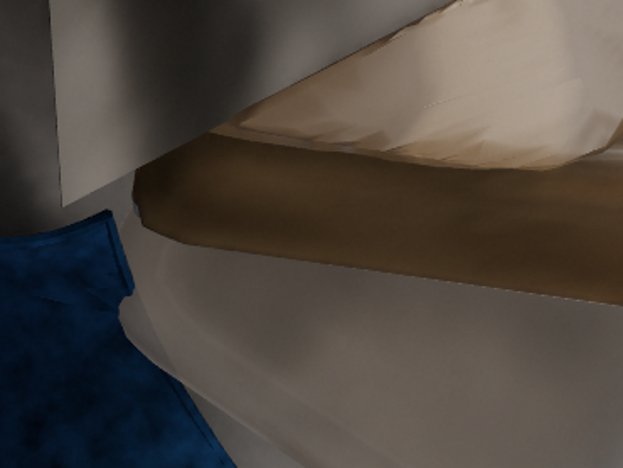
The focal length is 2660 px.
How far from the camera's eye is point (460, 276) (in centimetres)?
39.3

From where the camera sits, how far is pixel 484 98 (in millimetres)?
373

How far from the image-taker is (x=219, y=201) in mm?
389

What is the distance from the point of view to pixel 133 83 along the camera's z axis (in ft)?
1.202

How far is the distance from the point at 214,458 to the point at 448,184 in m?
0.092

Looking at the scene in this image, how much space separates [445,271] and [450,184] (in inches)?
0.54

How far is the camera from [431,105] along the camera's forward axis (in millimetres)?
372

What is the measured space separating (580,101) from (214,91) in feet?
0.170

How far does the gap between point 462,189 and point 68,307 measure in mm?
86

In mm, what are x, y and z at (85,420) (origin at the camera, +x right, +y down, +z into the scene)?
(-39, 32, 453)

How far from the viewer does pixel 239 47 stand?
36.8cm

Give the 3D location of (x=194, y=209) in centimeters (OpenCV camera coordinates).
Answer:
(-1.7, -0.4, 39.0)

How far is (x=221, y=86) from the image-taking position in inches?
14.50

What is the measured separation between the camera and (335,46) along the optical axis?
14.57 inches

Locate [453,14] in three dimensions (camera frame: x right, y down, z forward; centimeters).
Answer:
(2.0, -3.1, 37.0)

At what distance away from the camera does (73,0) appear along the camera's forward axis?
363mm

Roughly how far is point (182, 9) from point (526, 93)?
5.0cm
